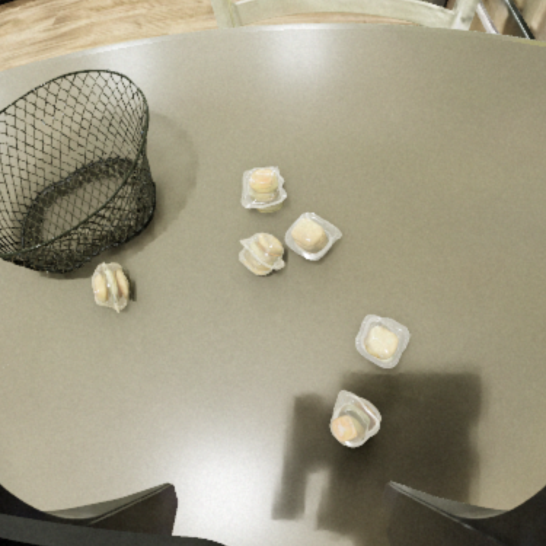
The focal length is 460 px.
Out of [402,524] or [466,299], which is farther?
[466,299]

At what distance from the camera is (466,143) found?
45.6 cm

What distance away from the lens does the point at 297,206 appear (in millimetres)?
433

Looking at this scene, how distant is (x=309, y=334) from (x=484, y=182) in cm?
24.1

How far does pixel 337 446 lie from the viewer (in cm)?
34.9

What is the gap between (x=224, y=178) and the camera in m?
0.450

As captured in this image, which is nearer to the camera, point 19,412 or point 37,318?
point 19,412

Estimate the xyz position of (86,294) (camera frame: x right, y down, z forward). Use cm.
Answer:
(-17.4, 1.8, 41.0)

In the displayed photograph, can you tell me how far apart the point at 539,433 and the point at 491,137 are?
0.310 metres

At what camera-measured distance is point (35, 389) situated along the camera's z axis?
377mm

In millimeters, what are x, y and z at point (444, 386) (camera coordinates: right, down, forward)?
(145, 93, 362)

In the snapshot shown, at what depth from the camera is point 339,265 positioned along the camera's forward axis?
0.408m

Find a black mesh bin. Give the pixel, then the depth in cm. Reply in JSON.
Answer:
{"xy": [141, 217], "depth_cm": 41.5}

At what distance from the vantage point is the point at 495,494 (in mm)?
324

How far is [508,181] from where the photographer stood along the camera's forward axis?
43.6cm

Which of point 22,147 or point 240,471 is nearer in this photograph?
point 240,471

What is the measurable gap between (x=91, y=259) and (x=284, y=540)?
0.986ft

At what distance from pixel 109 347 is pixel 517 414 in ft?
1.191
